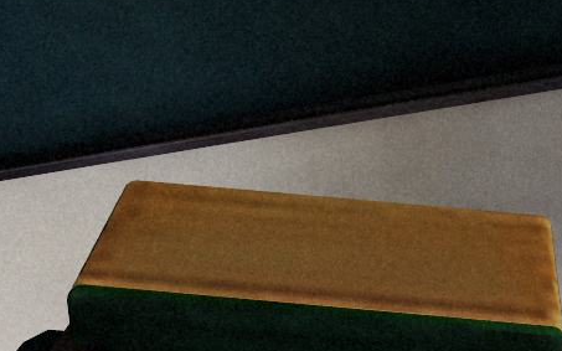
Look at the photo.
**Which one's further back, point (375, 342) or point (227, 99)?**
Point (227, 99)

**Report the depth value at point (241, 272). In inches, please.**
~5.3 inches

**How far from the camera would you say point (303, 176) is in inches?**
~9.5 inches

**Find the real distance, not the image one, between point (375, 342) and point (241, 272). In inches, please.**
~0.8 inches

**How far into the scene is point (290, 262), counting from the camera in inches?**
~5.4 inches

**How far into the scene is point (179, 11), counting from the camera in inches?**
~8.9 inches

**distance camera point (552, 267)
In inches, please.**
~5.5 inches

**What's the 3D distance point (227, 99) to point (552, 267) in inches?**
~4.4 inches

